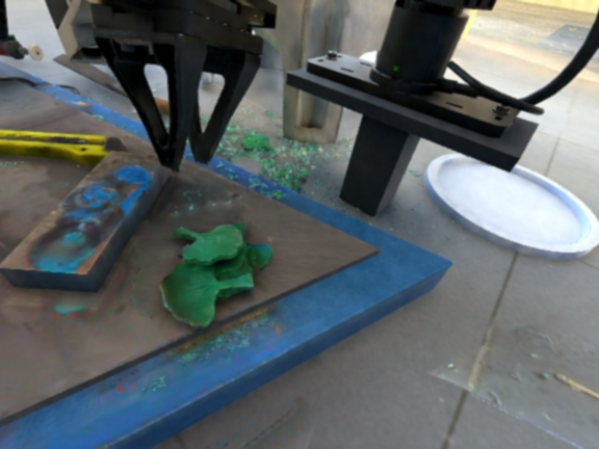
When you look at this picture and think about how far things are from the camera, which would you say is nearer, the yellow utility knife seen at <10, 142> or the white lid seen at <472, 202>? the yellow utility knife
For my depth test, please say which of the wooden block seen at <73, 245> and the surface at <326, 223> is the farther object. the surface at <326, 223>
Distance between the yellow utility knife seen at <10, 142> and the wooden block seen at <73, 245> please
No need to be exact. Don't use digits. eighteen centimetres
